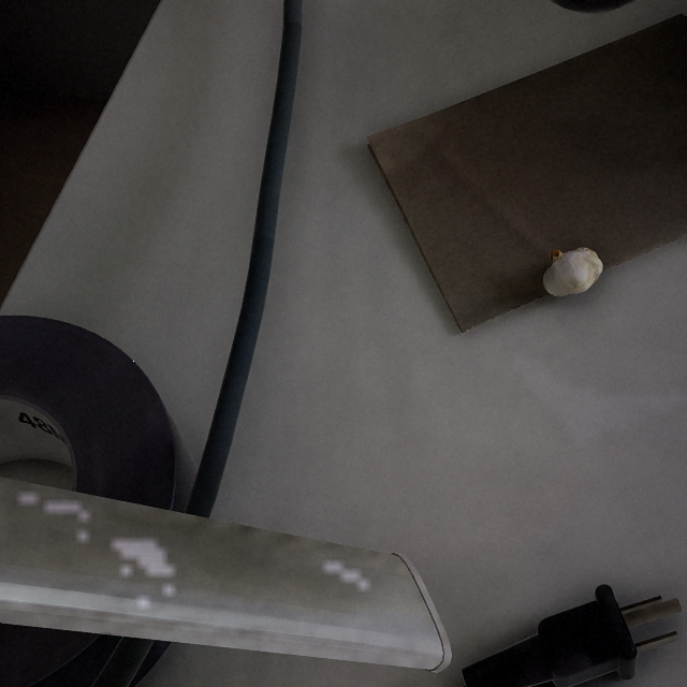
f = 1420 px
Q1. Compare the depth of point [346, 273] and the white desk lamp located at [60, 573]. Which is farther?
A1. Between point [346, 273] and the white desk lamp located at [60, 573], the one lying at greater depth is point [346, 273].

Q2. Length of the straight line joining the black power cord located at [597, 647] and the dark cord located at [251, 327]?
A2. The straight-line distance between the black power cord located at [597, 647] and the dark cord located at [251, 327] is 164 millimeters.

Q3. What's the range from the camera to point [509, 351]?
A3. The z-distance from the camera to point [509, 351] is 543 millimeters.

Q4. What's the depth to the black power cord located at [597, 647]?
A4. The black power cord located at [597, 647] appears at a camera distance of 457 millimeters.

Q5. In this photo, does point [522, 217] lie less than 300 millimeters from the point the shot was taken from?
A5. nope

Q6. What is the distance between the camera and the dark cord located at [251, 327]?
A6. The distance from the camera to the dark cord located at [251, 327] is 513 millimeters.

